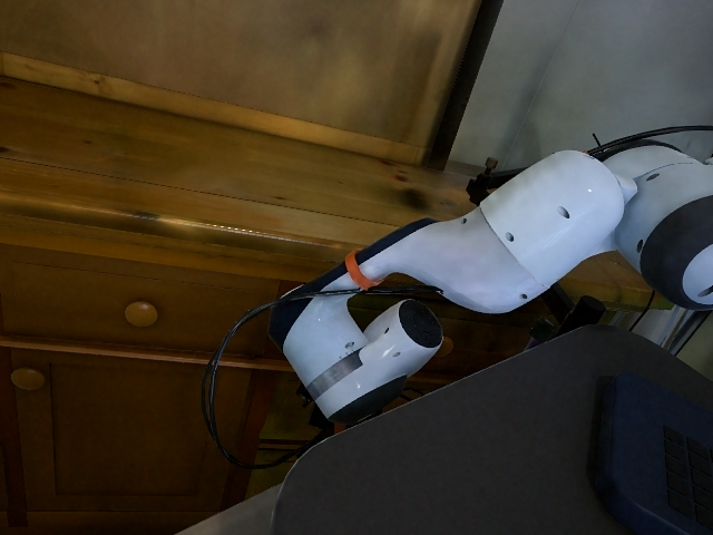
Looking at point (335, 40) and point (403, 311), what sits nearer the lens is point (403, 311).
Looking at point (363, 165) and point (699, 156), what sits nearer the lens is point (363, 165).
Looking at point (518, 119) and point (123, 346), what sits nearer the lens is point (123, 346).
